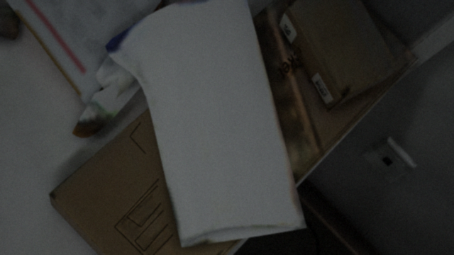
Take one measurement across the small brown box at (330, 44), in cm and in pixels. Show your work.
Real span ≈ 9.8 cm
Edge pixels: (300, 62), (373, 20)
Apparent span = √((373 − 300)² + (62 − 20)²) = 84 px
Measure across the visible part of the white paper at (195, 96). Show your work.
Real span ≈ 28.4 cm
Edge pixels: (171, 4), (234, 240)
Apparent span = √((234 − 171)² + (240 − 4)²) = 244 px
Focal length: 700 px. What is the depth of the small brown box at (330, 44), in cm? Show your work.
Depth = focal length × real span / apparent span = 700 × 9.8 / 84 = 81.7 cm
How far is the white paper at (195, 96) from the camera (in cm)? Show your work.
Depth = focal length × real span / apparent span = 700 × 28.4 / 244 = 81.5 cm
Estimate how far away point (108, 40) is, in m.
0.869
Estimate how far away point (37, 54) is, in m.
0.875
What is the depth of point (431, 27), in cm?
83.9
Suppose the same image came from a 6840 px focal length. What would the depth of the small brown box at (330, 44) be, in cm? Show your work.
Depth = focal length × real span / apparent span = 6840 × 9.8 / 84 = 798.0 cm
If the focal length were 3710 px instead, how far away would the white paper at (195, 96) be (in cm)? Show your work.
Depth = focal length × real span / apparent span = 3710 × 28.4 / 244 = 431.8 cm
